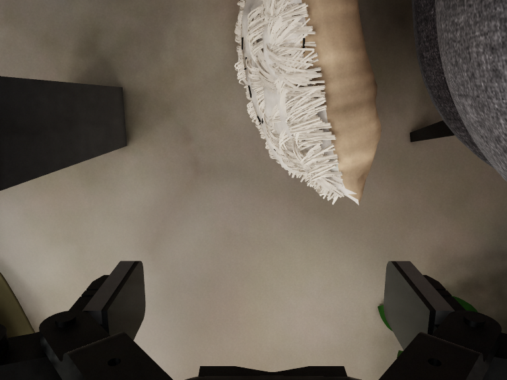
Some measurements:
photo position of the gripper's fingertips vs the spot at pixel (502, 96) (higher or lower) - Lower
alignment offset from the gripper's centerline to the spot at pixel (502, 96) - Right by 23 centimeters; up by 6 centimeters
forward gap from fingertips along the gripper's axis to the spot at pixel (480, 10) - 30 centimeters
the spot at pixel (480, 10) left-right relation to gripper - Right
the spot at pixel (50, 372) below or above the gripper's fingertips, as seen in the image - Below
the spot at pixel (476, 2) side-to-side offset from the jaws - Right by 21 centimeters
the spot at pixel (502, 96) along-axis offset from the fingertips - 27 centimeters
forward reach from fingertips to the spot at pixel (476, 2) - 30 centimeters
